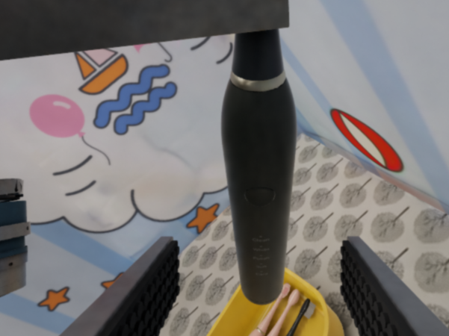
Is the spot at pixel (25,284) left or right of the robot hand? I'm going with left.
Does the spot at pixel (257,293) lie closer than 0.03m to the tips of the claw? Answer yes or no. no
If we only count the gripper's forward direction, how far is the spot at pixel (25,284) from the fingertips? 10.0in.
